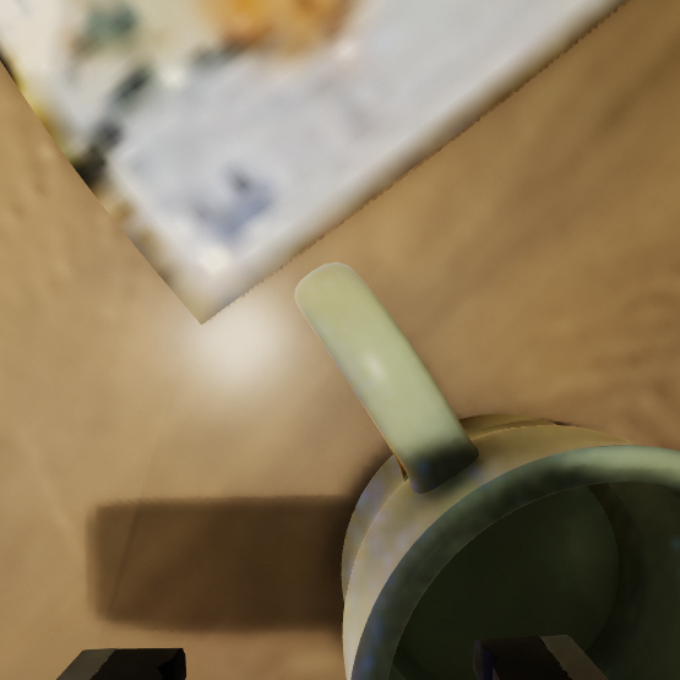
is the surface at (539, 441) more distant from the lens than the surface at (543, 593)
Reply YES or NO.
NO
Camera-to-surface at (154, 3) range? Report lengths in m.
0.174
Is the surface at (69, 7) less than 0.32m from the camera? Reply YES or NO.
YES
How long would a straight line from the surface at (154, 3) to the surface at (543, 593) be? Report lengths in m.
0.221
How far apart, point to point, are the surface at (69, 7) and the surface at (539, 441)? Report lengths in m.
0.187
